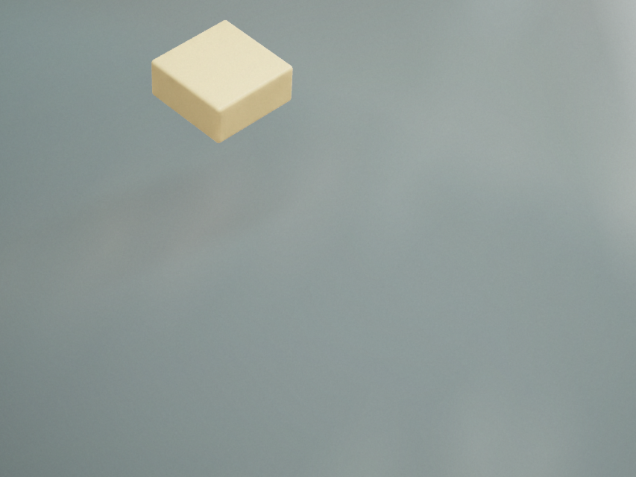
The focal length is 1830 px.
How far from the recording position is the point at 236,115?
515 millimetres

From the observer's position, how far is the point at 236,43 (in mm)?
528

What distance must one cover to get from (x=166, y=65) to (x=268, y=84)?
0.029 metres

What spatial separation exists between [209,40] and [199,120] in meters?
0.026

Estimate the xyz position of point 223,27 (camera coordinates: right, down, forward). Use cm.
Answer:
(-2.8, -6.1, 53.3)

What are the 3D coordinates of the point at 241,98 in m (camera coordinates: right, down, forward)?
(-0.021, -0.039, 0.512)

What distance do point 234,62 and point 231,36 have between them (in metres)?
0.012

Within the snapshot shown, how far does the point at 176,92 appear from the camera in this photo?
0.519 m

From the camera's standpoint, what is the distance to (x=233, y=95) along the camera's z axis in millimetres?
512

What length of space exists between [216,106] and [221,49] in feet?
0.081

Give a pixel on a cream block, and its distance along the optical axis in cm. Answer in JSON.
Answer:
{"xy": [241, 86], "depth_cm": 51.5}

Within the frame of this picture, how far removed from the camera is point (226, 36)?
530 mm

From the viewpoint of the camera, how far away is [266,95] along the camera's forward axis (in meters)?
0.520

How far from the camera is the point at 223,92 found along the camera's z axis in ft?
1.682

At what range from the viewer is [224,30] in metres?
0.532
